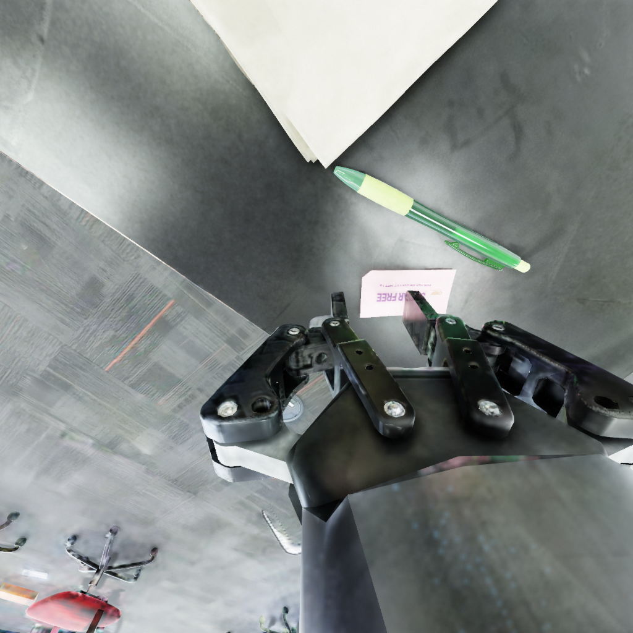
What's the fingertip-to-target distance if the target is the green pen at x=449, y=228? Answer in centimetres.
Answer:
6.3 cm
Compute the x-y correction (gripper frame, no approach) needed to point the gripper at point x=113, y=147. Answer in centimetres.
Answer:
left: 14.8 cm, up: 8.5 cm
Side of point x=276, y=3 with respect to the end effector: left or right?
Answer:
left
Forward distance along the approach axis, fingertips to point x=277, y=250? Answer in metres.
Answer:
0.026 m
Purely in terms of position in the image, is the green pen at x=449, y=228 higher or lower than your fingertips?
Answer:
higher
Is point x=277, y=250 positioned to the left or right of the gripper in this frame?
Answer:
left
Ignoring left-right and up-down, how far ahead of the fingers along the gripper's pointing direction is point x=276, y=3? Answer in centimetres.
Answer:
2.0 cm
